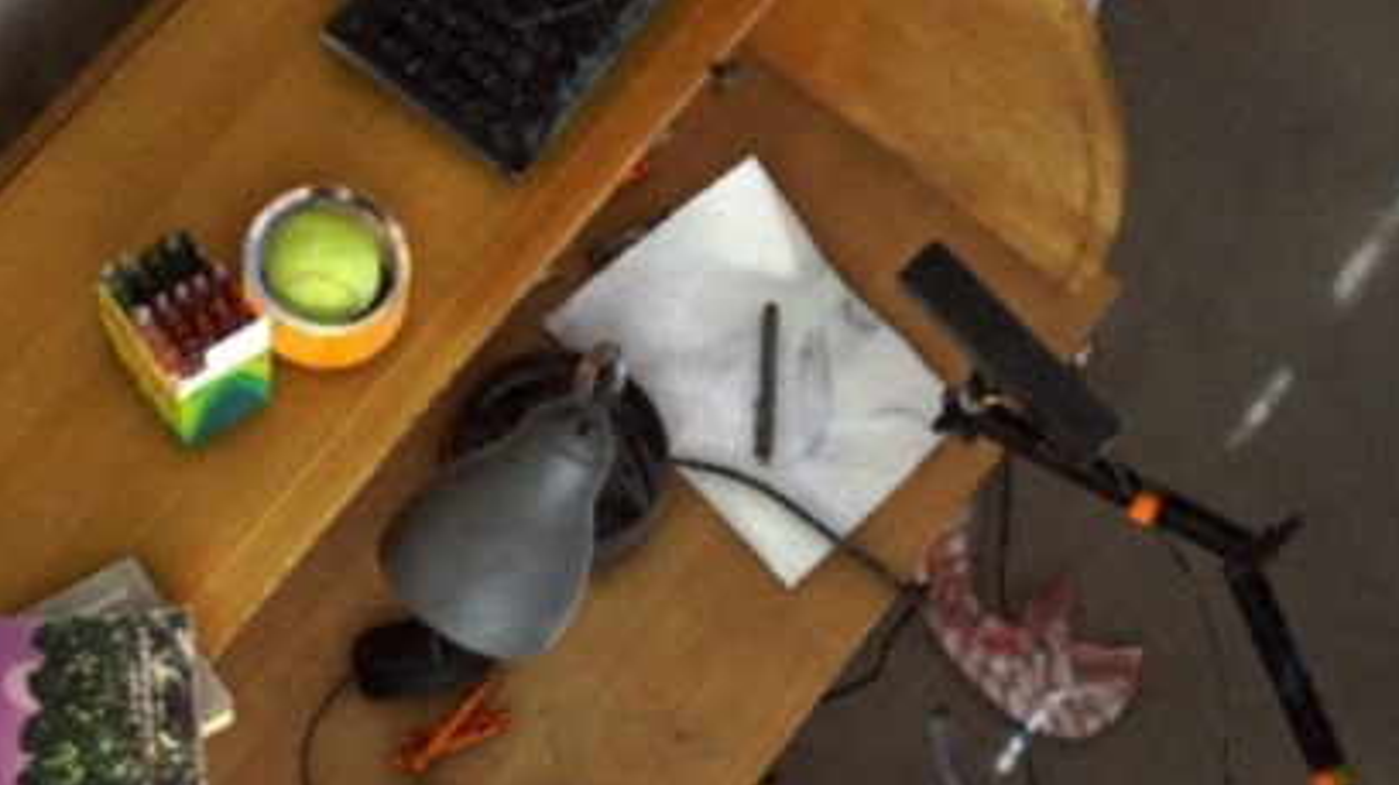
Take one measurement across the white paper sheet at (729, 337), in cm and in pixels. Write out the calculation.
Real span ~ 27.6 cm
Endpoints: (645, 236), (873, 510)
Span in the image = sqrt((873 - 645)**2 + (510 - 236)**2) = 356 px
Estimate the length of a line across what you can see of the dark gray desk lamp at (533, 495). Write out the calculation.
Real span ~ 16.3 cm
Endpoints: (449, 419), (613, 567)
Span in the image = sqrt((613 - 449)**2 + (567 - 419)**2) = 221 px
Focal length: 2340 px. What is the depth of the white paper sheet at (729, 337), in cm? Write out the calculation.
Depth = focal length * real span / span in the image = 2340 * 27.6 / 356 = 181.4 cm
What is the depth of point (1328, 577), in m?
2.696
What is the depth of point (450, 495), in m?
1.363
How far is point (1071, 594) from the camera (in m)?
2.626
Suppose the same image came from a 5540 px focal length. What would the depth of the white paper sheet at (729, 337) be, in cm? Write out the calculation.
Depth = focal length * real span / span in the image = 5540 * 27.6 / 356 = 429.5 cm
